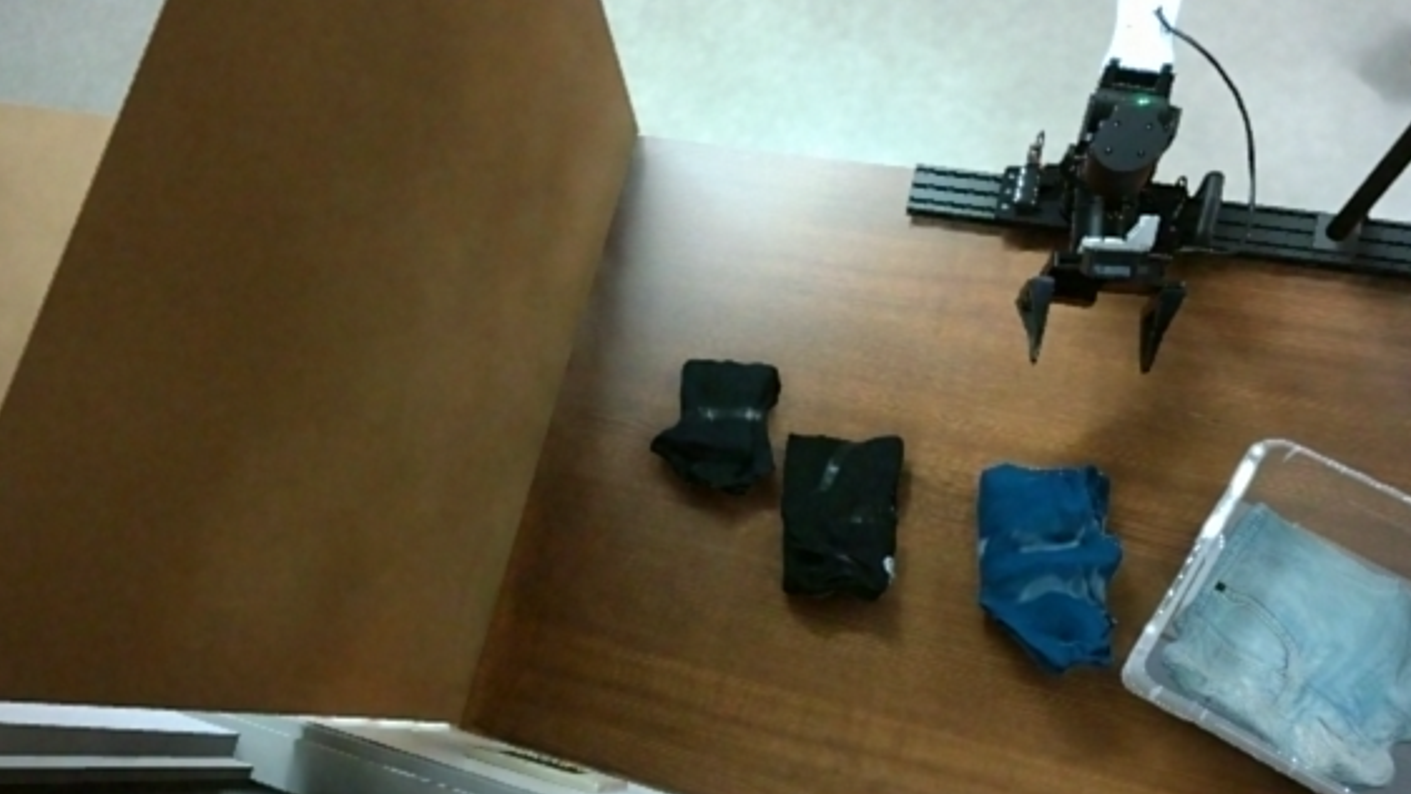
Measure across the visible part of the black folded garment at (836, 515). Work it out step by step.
Physical span: about 12.8 cm
Endpoints: (781, 511), (898, 520)
Span in the image = sqrt((898 - 781)^2 + (520 - 511)^2) = 117 px
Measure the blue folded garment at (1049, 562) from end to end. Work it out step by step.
Physical span: about 21.6 cm
Endpoints: (1049, 469), (1049, 675)
Span in the image = 675 - 469 = 206 px
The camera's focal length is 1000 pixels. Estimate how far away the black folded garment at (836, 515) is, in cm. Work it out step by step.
Depth = focal length * physical span / span in the image = 1000 * 12.8 / 117 = 109.4 cm
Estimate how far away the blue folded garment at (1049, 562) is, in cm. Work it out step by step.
Depth = focal length * physical span / span in the image = 1000 * 21.6 / 206 = 104.9 cm
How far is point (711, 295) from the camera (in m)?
1.252
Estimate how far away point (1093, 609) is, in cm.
101.0
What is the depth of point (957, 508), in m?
1.122
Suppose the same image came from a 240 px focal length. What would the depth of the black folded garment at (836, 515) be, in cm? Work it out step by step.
Depth = focal length * physical span / span in the image = 240 * 12.8 / 117 = 26.3 cm
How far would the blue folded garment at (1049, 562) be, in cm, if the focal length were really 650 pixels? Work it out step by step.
Depth = focal length * physical span / span in the image = 650 * 21.6 / 206 = 68.2 cm
